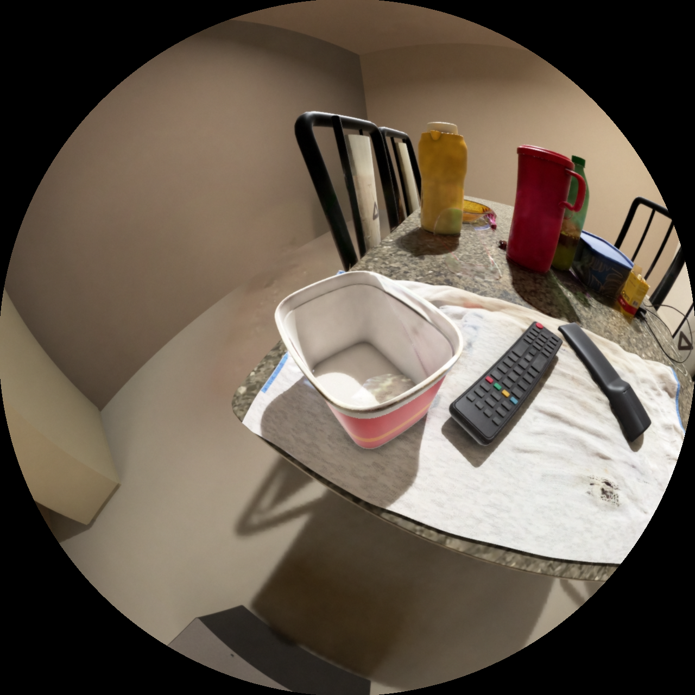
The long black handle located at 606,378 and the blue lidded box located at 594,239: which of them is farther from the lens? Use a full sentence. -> Of the long black handle located at 606,378 and the blue lidded box located at 594,239, the more distant from the viewpoint is the blue lidded box.
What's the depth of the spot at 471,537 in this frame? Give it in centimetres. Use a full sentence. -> The spot at 471,537 has a depth from the camera of 11.0 cm.
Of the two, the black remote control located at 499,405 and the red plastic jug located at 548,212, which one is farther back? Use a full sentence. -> Measured from the camera, the farther of the black remote control located at 499,405 and the red plastic jug located at 548,212 is the red plastic jug.
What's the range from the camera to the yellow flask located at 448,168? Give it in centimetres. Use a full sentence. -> Along the camera's viewing axis, the yellow flask located at 448,168 is 35.1 cm out.
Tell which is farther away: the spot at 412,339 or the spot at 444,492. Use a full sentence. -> Comparing the spot at 412,339 with the spot at 444,492, the object at greater depth is the spot at 412,339.
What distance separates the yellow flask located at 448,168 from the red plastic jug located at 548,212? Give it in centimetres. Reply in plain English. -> Straight-line distance, the yellow flask located at 448,168 to the red plastic jug located at 548,212: 20.9 cm.
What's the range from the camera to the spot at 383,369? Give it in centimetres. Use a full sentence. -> In this image, the depth of the spot at 383,369 is roughly 21.9 cm.
